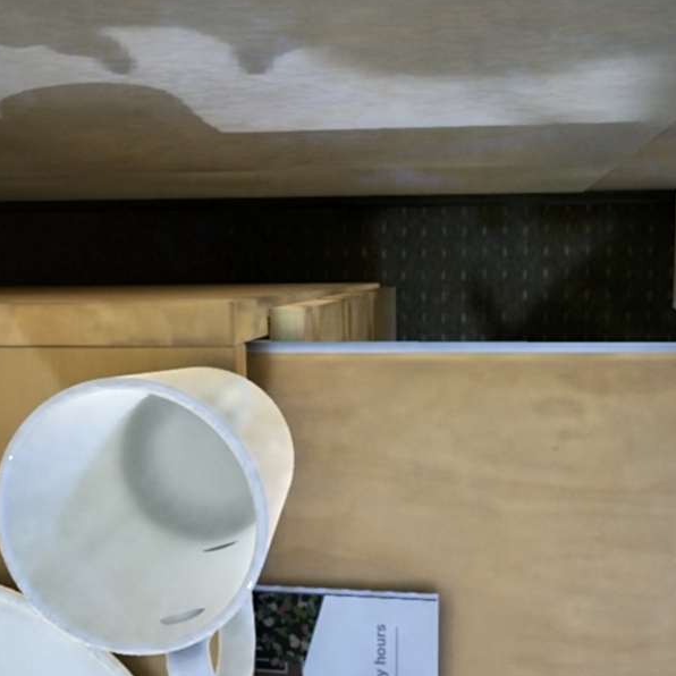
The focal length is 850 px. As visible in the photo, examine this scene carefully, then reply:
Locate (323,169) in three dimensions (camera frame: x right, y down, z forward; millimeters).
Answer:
(-12, -144, 734)

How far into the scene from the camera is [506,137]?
22.25 inches

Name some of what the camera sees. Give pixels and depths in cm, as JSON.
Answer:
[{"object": "white cup", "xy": [150, 472], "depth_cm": 37.1}]

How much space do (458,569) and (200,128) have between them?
12.14 inches

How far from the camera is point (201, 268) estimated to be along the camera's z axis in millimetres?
1131

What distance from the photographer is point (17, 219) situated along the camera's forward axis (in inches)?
45.93

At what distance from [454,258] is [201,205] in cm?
33.0

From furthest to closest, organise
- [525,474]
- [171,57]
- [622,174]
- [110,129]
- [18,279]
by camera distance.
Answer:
1. [18,279]
2. [622,174]
3. [110,129]
4. [525,474]
5. [171,57]

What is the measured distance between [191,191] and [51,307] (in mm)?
566

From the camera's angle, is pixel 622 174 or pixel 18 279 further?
pixel 18 279

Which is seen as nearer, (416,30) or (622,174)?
(416,30)

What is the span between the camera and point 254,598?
409 mm

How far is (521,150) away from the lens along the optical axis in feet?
2.039

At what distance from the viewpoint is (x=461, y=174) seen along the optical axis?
0.769 meters

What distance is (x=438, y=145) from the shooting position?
600mm

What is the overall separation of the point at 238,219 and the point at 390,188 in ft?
0.930

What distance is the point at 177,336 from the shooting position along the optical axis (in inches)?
14.53

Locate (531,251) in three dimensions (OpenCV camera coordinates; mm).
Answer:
(241, -108, 1058)
